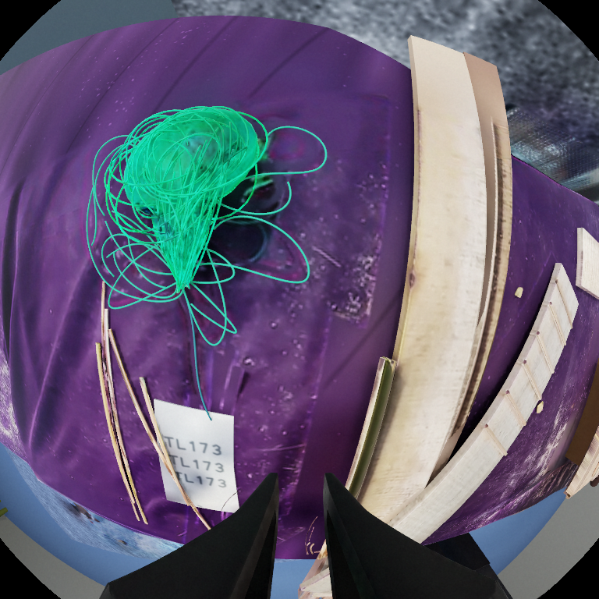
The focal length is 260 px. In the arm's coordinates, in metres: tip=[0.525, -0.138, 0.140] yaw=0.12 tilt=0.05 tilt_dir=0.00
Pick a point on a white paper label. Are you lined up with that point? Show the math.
White paper label: pixel (200, 473)
Where the gripper would land: (293, 385)
Gap right in the picture ≈ -0.082 m
Gap up in the picture ≈ -0.091 m
Picture right, in the arm's axes = (cos(yaw), sin(yaw)) = (cos(0.12), sin(0.12)) = (0.993, 0.120)
Picture up, in the arm's axes = (-sin(yaw), cos(yaw)) = (-0.120, 0.993)
Move = gap right × picture right + gap up × picture up = -0.082 × (0.993, 0.120) + (-0.091) × (-0.120, 0.993) = (-0.071, -0.100) m
Target = tip + move = (0.525, -0.138) + (-0.071, -0.100) = (0.454, -0.238) m
Length of the move = √((-0.071)² + (-0.100)²) = 0.123 m
Lined up (within 0.02 m)? 0.123 ≥ 0.02, so no
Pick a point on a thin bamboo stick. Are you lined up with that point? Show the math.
Thin bamboo stick: pixel (175, 475)
Where the gripper would land: (293, 385)
Gap right in the picture ≈ -0.106 m
Gap up in the picture ≈ -0.093 m
Picture right, in the arm's axes = (cos(yaw), sin(yaw)) = (cos(0.12), sin(0.12)) = (0.993, 0.120)
Picture up, in the arm's axes = (-sin(yaw), cos(yaw)) = (-0.120, 0.993)
Move = gap right × picture right + gap up × picture up = -0.106 × (0.993, 0.120) + (-0.093) × (-0.120, 0.993) = (-0.094, -0.105) m
Target = tip + move = (0.525, -0.138) + (-0.094, -0.105) = (0.431, -0.243) m
Length of the move = √((-0.094)² + (-0.105)²) = 0.141 m
Lined up (within 0.02 m)? 0.141 ≥ 0.02, so no
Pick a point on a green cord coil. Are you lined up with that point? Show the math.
Green cord coil: pixel (182, 148)
Where the gripper would land: (293, 385)
Gap right in the picture ≈ -0.071 m
Gap up in the picture ≈ 0.159 m
Picture right, in the arm's axes = (cos(yaw), sin(yaw)) = (cos(0.12), sin(0.12)) = (0.993, 0.120)
Picture up, in the arm's axes = (-sin(yaw), cos(yaw)) = (-0.120, 0.993)
Move = gap right × picture right + gap up × picture up = -0.071 × (0.993, 0.120) + 0.159 × (-0.120, 0.993) = (-0.090, 0.149) m
Target = tip + move = (0.525, -0.138) + (-0.090, 0.149) = (0.435, 0.011) m
Length of the move = √((-0.090)² + 0.149²) = 0.174 m
Lined up (within 0.02 m)? 0.174 ≥ 0.02, so no
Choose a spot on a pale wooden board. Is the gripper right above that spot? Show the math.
Pale wooden board: pixel (485, 452)
Where the gripper would land: (293, 385)
Gap right in the picture ≈ 0.173 m
Gap up in the picture ≈ -0.077 m
Picture right, in the arm's axes = (cos(yaw), sin(yaw)) = (cos(0.12), sin(0.12)) = (0.993, 0.120)
Picture up, in the arm's axes = (-sin(yaw), cos(yaw)) = (-0.120, 0.993)
Move = gap right × picture right + gap up × picture up = 0.173 × (0.993, 0.120) + (-0.077) × (-0.120, 0.993) = (0.181, -0.056) m
Target = tip + move = (0.525, -0.138) + (0.181, -0.056) = (0.706, -0.194) m
Length of the move = √(0.181² + (-0.056)²) = 0.189 m
Lined up (within 0.02 m)? 0.189 ≥ 0.02, so no
